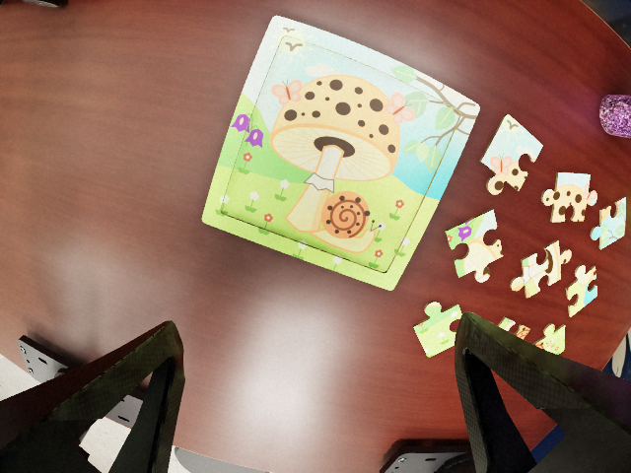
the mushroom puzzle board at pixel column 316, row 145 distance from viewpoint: 19.1 centimetres
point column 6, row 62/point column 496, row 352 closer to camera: point column 496, row 352
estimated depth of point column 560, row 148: 18.7 centimetres
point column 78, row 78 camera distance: 17.3 centimetres
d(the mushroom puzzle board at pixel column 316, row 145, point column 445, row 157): 8.3 centimetres
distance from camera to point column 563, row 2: 14.4 centimetres
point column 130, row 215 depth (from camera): 21.1 centimetres
